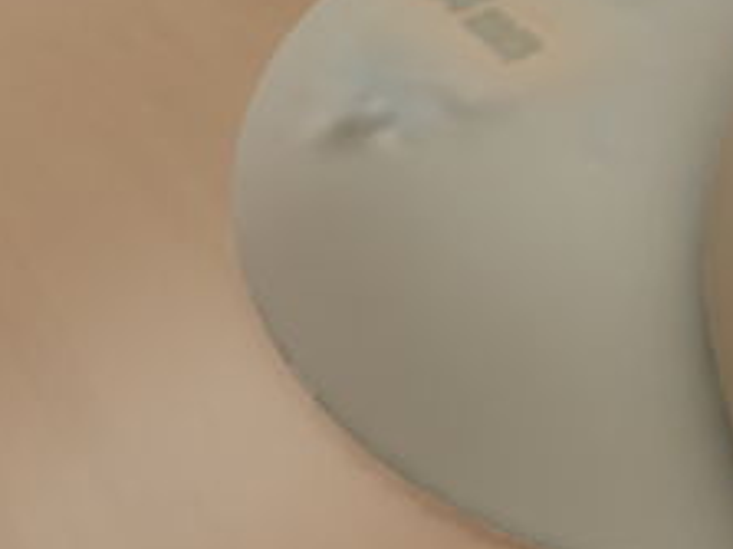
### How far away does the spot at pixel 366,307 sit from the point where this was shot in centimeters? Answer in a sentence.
That's 7.2 cm.

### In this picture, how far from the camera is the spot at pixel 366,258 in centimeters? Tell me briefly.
Around 7.4 cm.

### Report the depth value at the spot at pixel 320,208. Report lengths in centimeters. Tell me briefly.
Maybe 7.7 cm.

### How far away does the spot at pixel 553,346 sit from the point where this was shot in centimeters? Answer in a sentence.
Its depth is about 7.0 cm.

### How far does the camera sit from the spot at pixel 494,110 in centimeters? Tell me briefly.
Close to 8.1 cm.

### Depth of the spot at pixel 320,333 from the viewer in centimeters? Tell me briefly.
7.1 cm or so.

